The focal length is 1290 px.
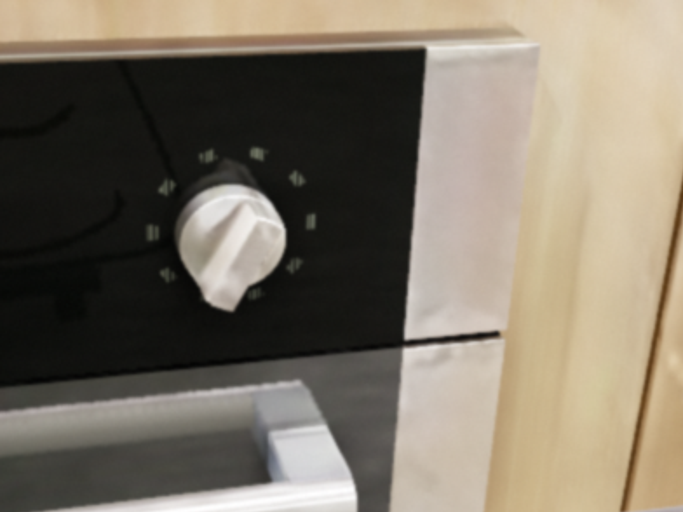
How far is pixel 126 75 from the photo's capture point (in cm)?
43.3

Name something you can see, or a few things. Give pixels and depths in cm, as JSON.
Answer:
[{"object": "control knob", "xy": [253, 239], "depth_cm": 43.8}]

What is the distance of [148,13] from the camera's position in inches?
17.78

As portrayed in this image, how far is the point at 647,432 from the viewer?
601 mm

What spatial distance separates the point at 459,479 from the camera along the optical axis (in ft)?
1.790

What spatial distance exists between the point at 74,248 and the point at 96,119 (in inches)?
1.87

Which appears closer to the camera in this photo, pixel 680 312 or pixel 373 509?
pixel 373 509

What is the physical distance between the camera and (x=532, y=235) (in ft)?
1.762

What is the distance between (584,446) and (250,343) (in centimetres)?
19.1

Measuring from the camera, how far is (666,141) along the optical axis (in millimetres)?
536

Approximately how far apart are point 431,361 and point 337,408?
0.042 m

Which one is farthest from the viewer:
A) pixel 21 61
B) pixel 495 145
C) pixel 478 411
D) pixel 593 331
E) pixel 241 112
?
pixel 593 331

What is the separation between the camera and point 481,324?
514 millimetres

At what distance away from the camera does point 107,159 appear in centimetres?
44.2

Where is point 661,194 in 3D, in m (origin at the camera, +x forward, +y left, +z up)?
(0.547, -0.135, 0.026)

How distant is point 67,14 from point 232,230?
0.303ft

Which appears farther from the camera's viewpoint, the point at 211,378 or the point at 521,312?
the point at 521,312

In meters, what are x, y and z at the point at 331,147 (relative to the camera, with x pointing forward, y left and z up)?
(0.464, 0.003, 0.039)
